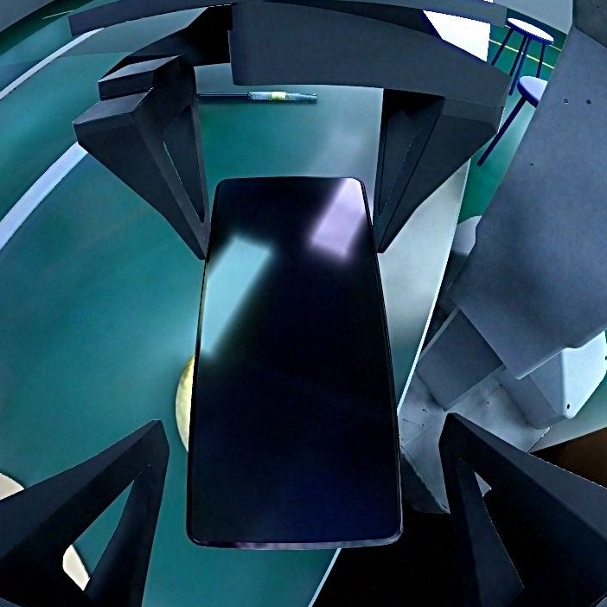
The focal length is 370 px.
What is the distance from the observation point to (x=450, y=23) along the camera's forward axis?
606mm

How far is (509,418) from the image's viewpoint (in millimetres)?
688

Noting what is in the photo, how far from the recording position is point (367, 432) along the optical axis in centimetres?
11.6

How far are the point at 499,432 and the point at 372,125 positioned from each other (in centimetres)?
64.0

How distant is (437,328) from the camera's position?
79.3cm

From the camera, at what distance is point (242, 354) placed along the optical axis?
12.8cm

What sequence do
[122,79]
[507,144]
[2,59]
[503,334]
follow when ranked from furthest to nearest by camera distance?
[507,144], [2,59], [503,334], [122,79]

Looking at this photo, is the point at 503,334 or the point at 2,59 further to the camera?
the point at 2,59

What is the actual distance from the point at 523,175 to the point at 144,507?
383 mm

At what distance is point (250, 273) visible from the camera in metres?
0.144

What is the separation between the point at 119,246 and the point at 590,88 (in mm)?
400

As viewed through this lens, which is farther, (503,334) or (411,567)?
(411,567)

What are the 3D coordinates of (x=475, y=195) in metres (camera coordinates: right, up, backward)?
(0.680, 0.438, -1.349)

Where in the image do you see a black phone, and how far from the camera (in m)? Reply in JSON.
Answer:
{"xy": [305, 377], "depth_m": 0.125}

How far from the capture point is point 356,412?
4.68 inches

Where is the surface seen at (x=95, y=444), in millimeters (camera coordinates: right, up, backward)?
(-134, -88, -203)

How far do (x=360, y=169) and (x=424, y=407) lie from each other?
53.2 centimetres

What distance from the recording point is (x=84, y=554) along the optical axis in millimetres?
166
